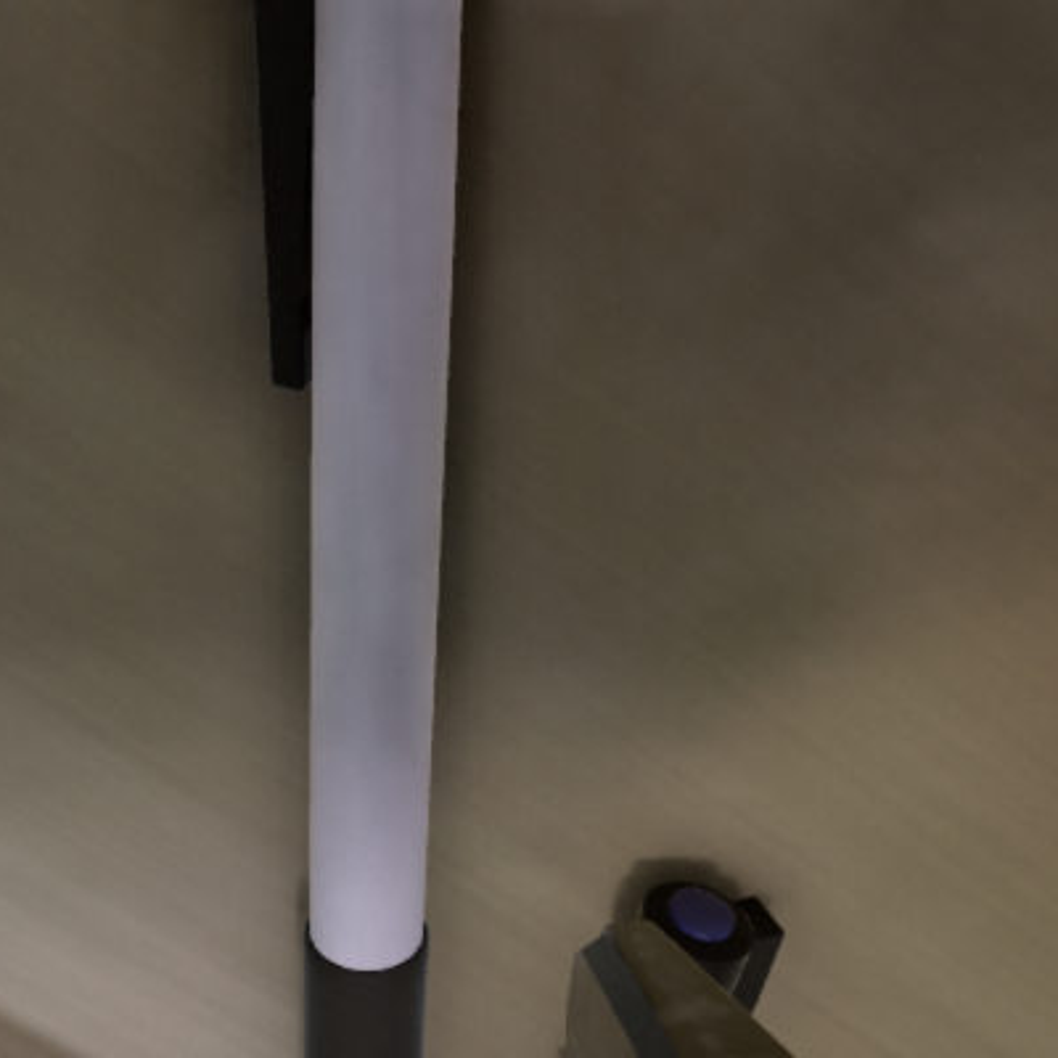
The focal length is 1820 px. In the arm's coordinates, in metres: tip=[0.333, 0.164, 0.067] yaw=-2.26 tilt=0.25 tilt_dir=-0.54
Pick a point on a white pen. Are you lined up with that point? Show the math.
White pen: at (329, 183)
Going straight down, the gripper lands at: (264, 541)
Error right in the image ≈ 0.005 m
Error up in the image ≈ 0.033 m
Image right, in the arm's axes = (cos(yaw), sin(yaw)) = (cos(-2.26), sin(-2.26)) = (-0.636, -0.772)
Image up, in the arm's axes = (-sin(yaw), cos(yaw)) = (0.772, -0.636)
Move = error right × image right + error up × image up = 0.005 × (-0.636, -0.772) + 0.033 × (0.772, -0.636) = (0.022, -0.025) m
Target = tip + move = (0.333, 0.164) + (0.022, -0.025) = (0.355, 0.139) m
Length of the move = √(0.022² + (-0.025)²) = 0.033 m
Lined up (within 0.02 m)? 0.033 ≥ 0.02, so no
